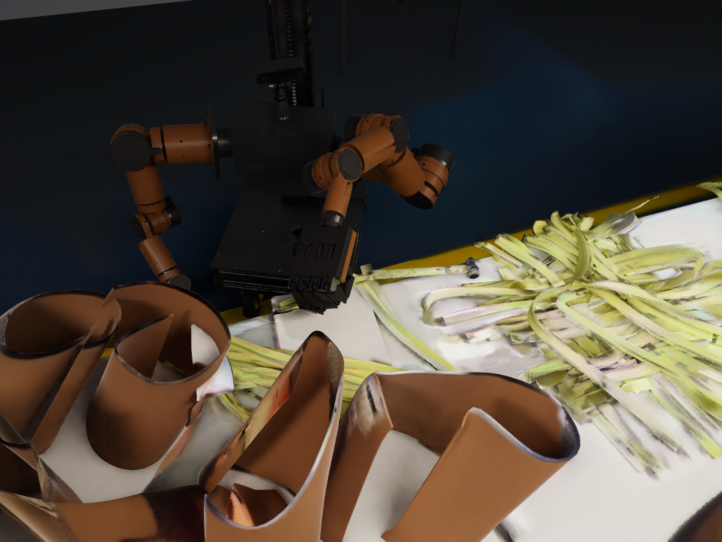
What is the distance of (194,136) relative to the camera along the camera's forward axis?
5.597 ft

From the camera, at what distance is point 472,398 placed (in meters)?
0.845

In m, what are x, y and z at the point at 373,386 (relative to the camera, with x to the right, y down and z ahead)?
(0.020, 0.182, 0.797)

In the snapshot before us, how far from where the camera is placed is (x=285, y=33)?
5.512 feet

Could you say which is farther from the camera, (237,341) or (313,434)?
(237,341)

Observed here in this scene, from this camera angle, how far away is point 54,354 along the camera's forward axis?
0.839 metres

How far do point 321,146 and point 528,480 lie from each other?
1.231 m

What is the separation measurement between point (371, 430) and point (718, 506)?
69.3cm

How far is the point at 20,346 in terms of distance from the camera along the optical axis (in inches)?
42.21

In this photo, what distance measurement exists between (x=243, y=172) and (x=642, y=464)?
1455 millimetres

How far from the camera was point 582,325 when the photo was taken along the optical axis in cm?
121.4

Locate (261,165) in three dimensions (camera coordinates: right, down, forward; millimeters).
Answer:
(-348, -367, 1755)

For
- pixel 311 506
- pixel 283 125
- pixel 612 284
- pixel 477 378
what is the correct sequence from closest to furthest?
1. pixel 311 506
2. pixel 477 378
3. pixel 612 284
4. pixel 283 125

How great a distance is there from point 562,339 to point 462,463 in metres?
0.539

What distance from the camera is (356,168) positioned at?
3.813ft

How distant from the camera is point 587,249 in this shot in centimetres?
132.4

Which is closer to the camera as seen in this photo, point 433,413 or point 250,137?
point 433,413
